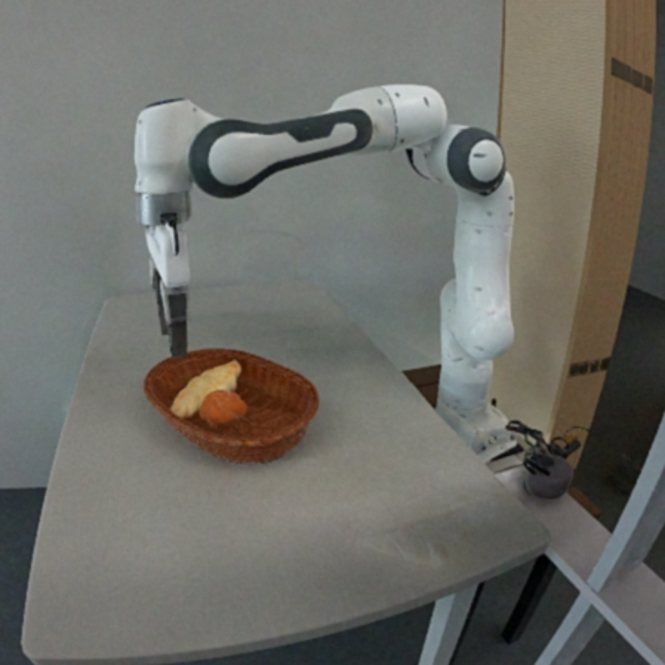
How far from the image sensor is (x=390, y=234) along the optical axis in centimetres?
159.5

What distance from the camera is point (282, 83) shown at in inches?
50.31

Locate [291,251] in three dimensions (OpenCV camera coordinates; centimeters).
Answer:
(-13.9, -26.8, 151.3)

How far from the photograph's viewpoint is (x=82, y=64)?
1.07 meters

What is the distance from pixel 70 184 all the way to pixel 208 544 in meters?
1.17

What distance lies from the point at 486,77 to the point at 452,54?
0.17 m

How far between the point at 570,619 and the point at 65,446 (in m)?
0.83

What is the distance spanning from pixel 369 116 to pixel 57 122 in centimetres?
107.2

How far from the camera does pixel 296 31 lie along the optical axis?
1217 mm

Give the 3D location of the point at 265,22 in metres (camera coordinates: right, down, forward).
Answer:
(-0.226, -0.933, 1.180)

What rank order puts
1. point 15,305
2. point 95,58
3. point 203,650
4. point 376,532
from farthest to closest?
point 15,305
point 95,58
point 376,532
point 203,650

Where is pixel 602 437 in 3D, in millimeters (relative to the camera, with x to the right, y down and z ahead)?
(1266, 532, 1909)

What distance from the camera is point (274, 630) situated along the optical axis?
1.422ft

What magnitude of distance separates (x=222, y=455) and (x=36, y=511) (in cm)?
134.4

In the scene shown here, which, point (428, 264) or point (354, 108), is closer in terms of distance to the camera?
point (354, 108)

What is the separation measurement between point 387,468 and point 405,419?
140 millimetres

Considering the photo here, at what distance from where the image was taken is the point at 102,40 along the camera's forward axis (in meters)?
1.06

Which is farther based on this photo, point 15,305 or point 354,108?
point 15,305

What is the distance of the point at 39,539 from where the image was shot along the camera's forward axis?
50.5 centimetres

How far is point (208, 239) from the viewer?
4.641ft

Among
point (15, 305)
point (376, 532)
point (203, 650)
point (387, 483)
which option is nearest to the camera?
point (203, 650)

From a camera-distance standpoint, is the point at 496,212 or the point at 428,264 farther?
the point at 428,264

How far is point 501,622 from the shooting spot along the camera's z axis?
1125 mm
